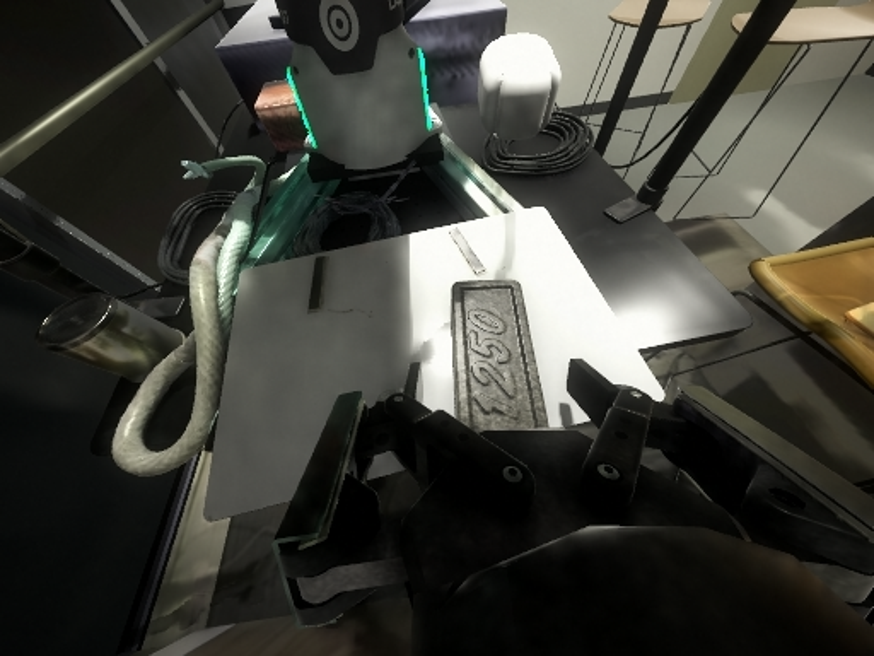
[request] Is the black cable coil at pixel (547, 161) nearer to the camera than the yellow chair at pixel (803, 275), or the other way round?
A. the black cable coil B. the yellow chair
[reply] A
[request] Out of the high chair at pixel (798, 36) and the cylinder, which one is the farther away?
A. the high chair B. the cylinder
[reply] A
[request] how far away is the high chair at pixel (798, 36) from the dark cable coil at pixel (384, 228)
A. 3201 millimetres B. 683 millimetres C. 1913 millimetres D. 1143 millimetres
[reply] C
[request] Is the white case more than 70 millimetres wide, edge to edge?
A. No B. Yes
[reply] B
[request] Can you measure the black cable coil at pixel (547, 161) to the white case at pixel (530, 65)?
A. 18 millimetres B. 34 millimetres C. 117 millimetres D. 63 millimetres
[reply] C
